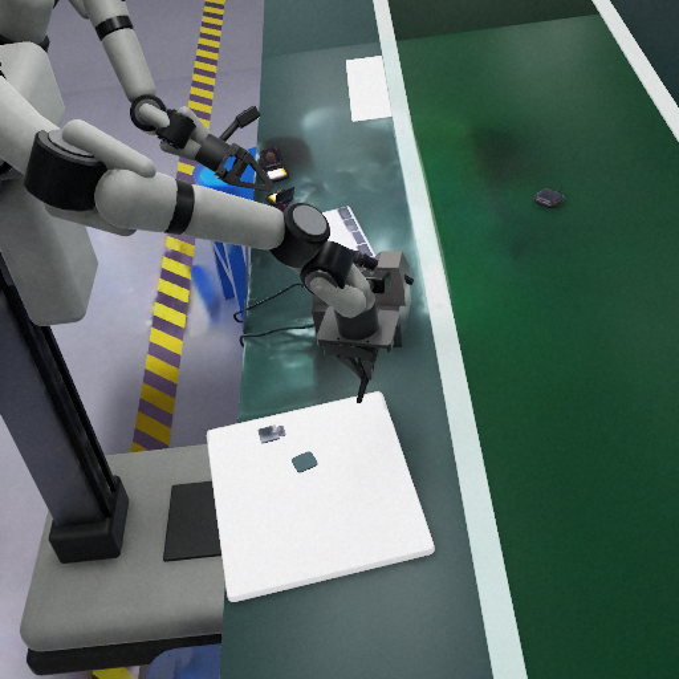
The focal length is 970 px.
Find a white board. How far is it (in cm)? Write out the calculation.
Position in the image: (255, 513)
Opposite edges: (217, 517), (408, 471)
Size in the image = √((408 - 217)² + (517 - 471)²) = 196 px
True size ≈ 26.5 cm
Distance = focal length · true size / size in the image = 970 · 26.5 / 196 = 131.1 cm
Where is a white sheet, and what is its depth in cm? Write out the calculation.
Position in the image: (371, 70)
Opposite edges: (349, 91), (387, 86)
Size in the image = √((387 - 349)² + (91 - 86)²) = 38 px
True size ≈ 8.7 cm
Distance = focal length · true size / size in the image = 970 · 8.7 / 38 = 222.1 cm
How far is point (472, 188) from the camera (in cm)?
184.4
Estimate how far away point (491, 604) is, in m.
1.158
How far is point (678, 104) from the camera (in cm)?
197.9
